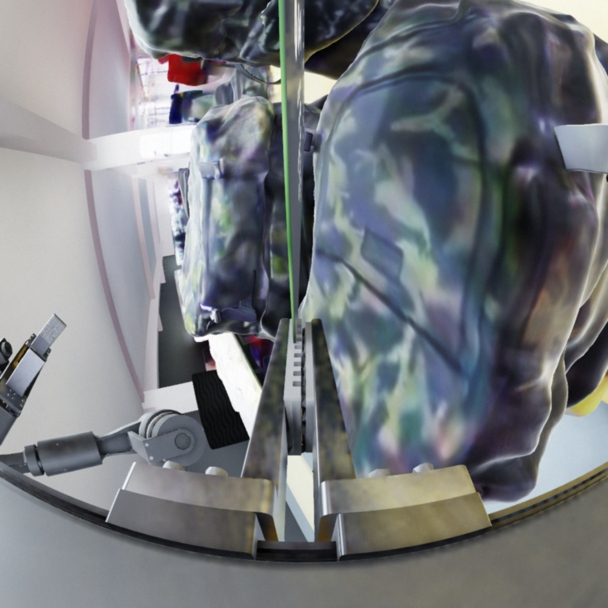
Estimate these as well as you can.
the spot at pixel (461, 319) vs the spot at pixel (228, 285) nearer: the spot at pixel (461, 319)
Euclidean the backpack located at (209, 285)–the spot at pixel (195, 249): 10.6 centimetres
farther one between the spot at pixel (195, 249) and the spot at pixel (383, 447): the spot at pixel (195, 249)
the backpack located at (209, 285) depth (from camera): 47.3 centimetres
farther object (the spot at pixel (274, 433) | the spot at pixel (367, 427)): the spot at pixel (367, 427)
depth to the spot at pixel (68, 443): 31.9 centimetres
